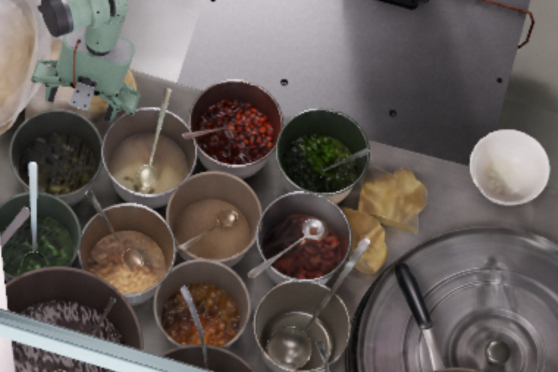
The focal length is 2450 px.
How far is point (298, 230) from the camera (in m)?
3.51
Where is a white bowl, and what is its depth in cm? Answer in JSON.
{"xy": [497, 162], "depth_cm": 358.5}
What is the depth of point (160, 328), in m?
3.38
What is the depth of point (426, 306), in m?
3.47
